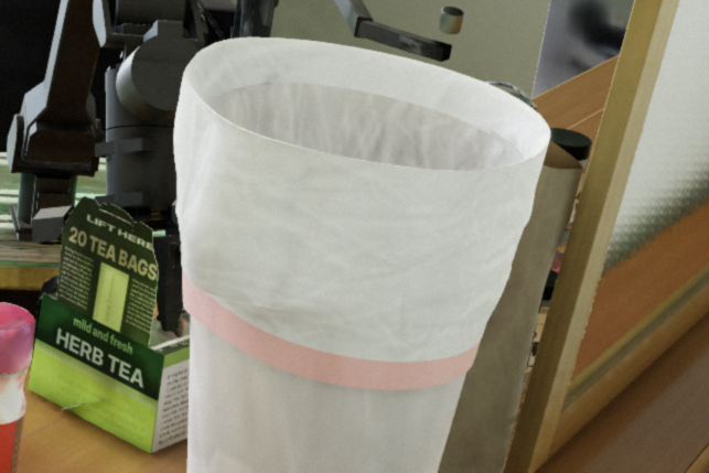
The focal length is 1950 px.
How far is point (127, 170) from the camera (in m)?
1.48
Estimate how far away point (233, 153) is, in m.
1.16
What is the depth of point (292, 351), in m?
1.22
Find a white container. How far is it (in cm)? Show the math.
Position in the image: (302, 180)
Endpoints: (176, 172), (513, 257)
Size in pixels = sqrt((513 - 176)^2 + (257 - 172)^2) = 348 px
Physical size ≈ 21.9 cm
Distance from the camera = focal length * physical size / size in pixels = 1950 * 21.9 / 348 = 122.7 cm
